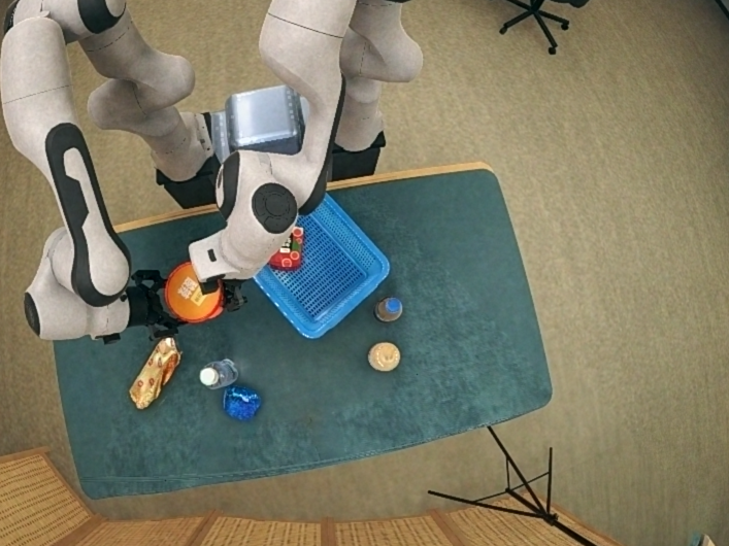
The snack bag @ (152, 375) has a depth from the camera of 90.3 cm.
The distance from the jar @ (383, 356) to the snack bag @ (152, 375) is 58.3 cm.
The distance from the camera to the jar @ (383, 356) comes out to 92.4 cm.
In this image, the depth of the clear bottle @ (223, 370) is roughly 84.3 cm.
